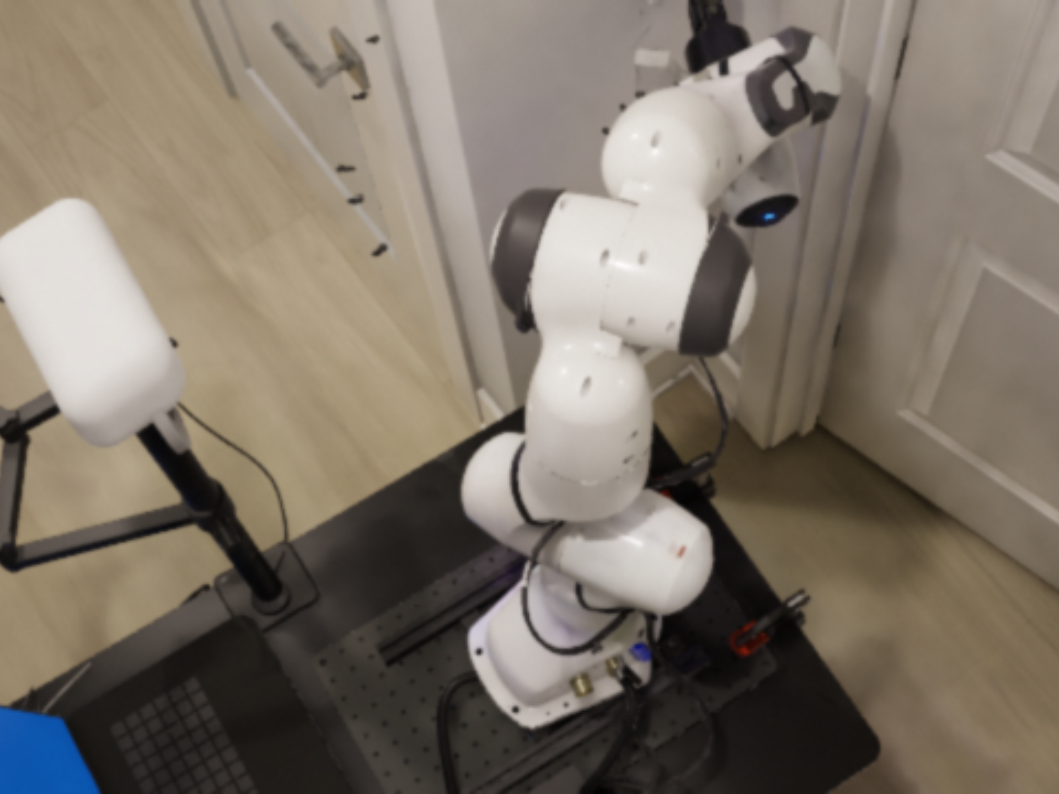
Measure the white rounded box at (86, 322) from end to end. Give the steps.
True size ~ 19.0 cm
Edges: (29, 218), (143, 427)
Size in pixels = sqrt((143 - 29)**2 + (427 - 218)**2) = 238 px
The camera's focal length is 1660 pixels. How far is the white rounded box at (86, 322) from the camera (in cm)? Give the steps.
Distance from the camera = focal length * true size / size in pixels = 1660 * 19.0 / 238 = 132.5 cm
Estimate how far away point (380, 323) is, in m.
3.029
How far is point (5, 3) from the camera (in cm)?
334.9
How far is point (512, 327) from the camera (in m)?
2.411
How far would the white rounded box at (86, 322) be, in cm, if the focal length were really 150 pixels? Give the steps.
Distance from the camera = focal length * true size / size in pixels = 150 * 19.0 / 238 = 12.0 cm
